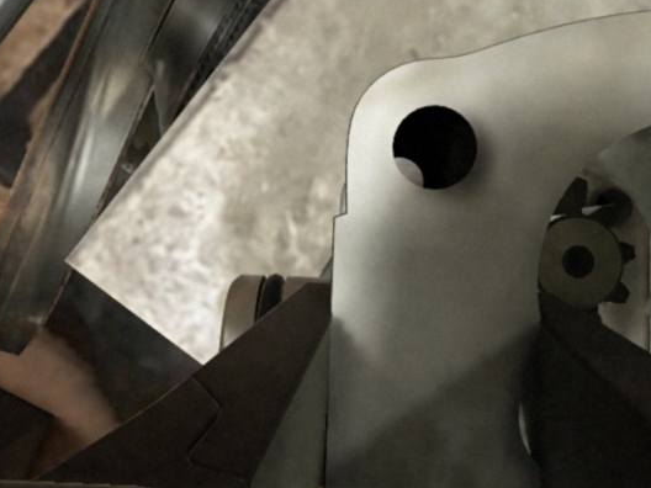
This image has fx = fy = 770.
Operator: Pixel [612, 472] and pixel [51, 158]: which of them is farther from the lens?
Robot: Pixel [51, 158].
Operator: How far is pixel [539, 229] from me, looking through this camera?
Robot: 9.5 cm.
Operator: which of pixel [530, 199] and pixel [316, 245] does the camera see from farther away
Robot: Pixel [316, 245].
